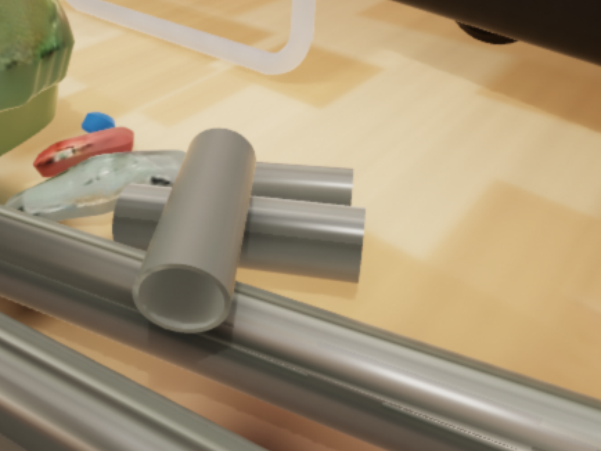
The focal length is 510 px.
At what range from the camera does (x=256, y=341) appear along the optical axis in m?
0.16

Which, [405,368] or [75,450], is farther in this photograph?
[405,368]

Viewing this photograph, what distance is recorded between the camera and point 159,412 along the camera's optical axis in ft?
0.46

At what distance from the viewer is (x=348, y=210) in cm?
21.0

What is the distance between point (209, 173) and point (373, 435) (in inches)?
3.84

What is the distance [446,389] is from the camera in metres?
0.15

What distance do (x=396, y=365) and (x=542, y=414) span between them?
39 mm

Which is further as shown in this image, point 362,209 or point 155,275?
point 362,209

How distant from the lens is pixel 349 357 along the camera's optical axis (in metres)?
0.16

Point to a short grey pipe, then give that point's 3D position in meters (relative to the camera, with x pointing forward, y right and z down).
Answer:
[184, 246], at (0.147, -0.033, 0.006)

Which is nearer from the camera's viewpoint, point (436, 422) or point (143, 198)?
point (436, 422)

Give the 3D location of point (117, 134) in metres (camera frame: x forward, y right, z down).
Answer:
(0.281, -0.104, -0.051)

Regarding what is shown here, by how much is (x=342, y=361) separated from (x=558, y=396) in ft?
0.20

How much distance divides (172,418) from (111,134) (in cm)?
18.9

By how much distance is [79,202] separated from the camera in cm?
24.2

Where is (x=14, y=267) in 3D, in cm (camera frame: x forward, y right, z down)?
(18.9, -10.8, 1.6)

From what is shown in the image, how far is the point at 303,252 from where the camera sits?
205 millimetres

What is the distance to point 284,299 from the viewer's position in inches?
6.98
